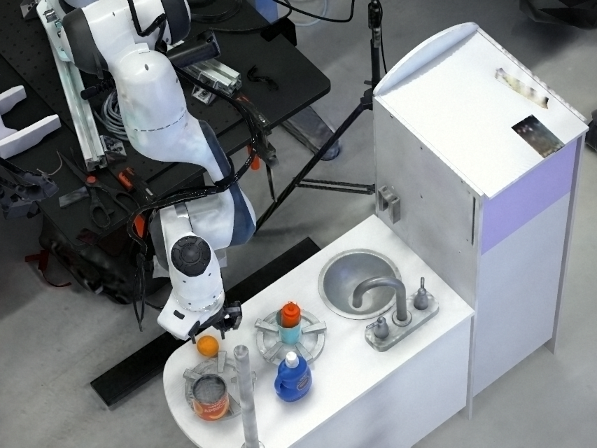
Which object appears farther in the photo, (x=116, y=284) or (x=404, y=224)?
(x=116, y=284)

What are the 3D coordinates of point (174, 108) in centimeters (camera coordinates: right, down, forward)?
(-20.3, -18.8, 280.1)

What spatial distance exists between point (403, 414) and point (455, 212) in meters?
0.514

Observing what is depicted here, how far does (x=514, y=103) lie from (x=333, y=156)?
102.7 cm

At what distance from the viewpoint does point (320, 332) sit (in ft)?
10.704

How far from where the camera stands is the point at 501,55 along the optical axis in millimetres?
3157

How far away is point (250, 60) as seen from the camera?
10.991 feet

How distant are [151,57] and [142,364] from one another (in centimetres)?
112.9

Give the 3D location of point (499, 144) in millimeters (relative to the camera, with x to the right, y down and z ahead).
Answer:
(357, -141, 3042)

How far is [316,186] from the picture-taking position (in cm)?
385.6

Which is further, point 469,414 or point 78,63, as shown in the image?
point 469,414

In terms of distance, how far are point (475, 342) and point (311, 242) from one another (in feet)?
2.051

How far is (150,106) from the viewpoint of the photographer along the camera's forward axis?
277.7cm

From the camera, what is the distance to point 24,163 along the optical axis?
323.8 cm

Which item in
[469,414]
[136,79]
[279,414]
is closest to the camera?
[136,79]

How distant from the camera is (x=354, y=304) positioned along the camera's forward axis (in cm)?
319.7

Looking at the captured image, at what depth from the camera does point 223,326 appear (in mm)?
3160
